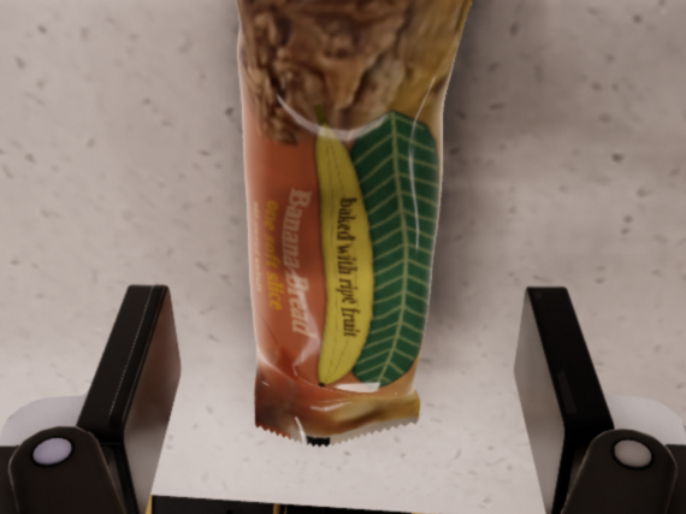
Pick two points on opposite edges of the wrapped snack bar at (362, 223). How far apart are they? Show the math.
True size ~ 4.0 cm
Endpoints: (248, 223), (438, 223)
Size in pixels = 438 - 248 = 190 px
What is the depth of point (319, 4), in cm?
15.8
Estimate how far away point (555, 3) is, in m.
0.175
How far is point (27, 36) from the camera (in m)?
0.179
